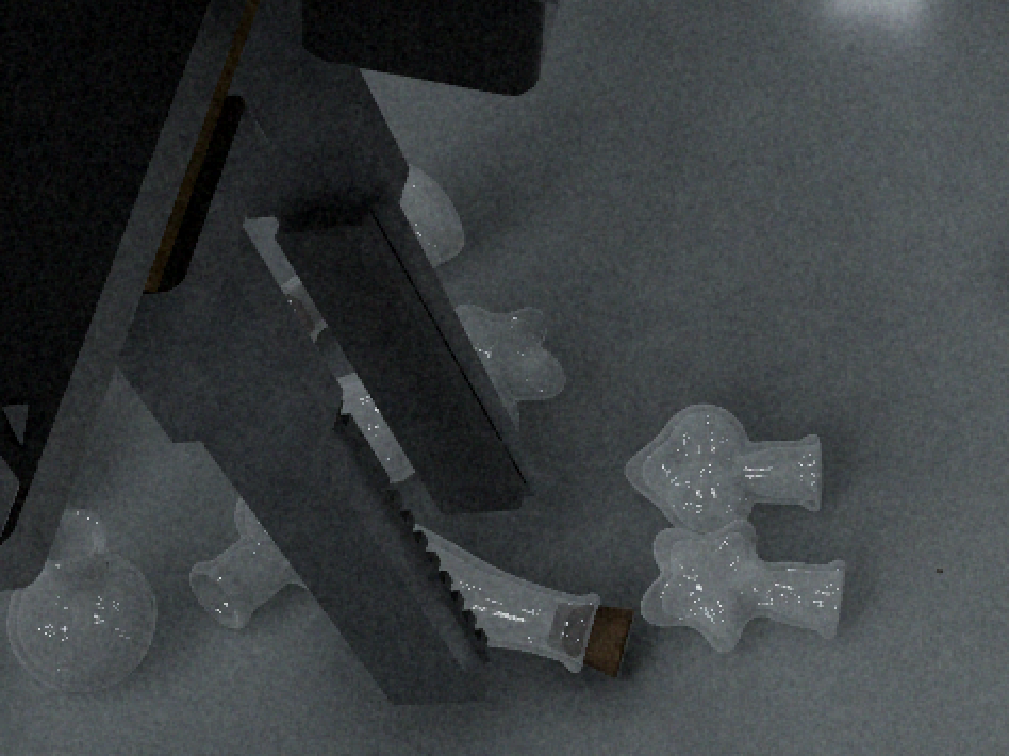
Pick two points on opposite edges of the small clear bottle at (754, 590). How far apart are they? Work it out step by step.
Actual span ≈ 2.3 cm
Edge pixels: (662, 571), (840, 609)
Span in pixels = √((840 − 662)² + (609 − 571)²) = 182 px
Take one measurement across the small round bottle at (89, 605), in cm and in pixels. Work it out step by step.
Actual span ≈ 1.8 cm
Edge pixels: (42, 683), (121, 555)
Span in pixels = √((121 − 42)² + (683 − 555)²) = 150 px
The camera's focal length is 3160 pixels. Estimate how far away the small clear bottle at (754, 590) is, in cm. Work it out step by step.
Depth = focal length × actual span ÷ span in pixels = 3160 × 2.3 ÷ 182 = 39.9 cm
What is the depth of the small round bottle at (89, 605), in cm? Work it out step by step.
Depth = focal length × actual span ÷ span in pixels = 3160 × 1.8 ÷ 150 = 37.9 cm
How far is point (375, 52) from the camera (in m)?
0.308
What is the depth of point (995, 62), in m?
0.486
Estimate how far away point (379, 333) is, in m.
0.378
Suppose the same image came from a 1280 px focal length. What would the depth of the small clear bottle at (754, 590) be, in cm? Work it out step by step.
Depth = focal length × actual span ÷ span in pixels = 1280 × 2.3 ÷ 182 = 16.2 cm
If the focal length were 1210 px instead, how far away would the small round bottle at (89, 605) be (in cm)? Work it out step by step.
Depth = focal length × actual span ÷ span in pixels = 1210 × 1.8 ÷ 150 = 14.5 cm
